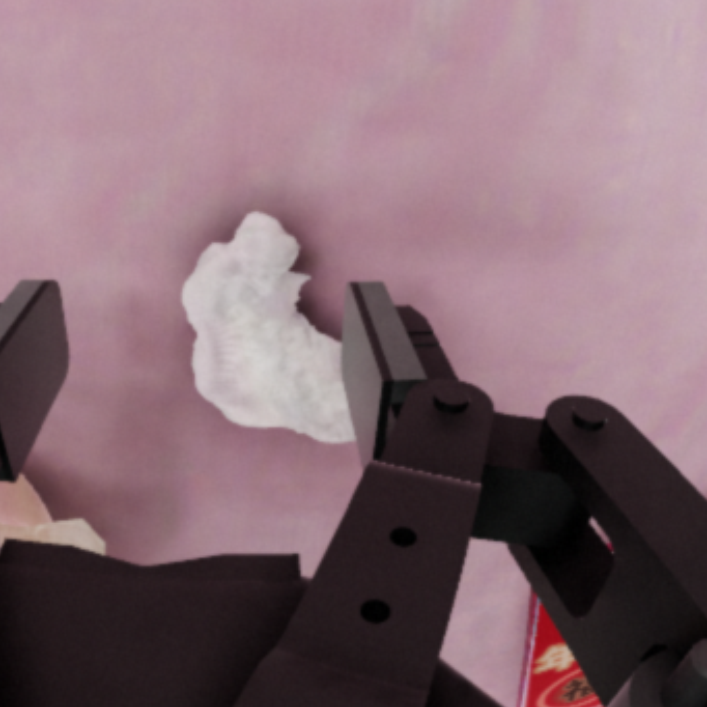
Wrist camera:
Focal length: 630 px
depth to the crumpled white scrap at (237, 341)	0.14 m.
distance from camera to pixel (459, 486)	0.06 m.
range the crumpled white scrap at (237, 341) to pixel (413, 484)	0.08 m.
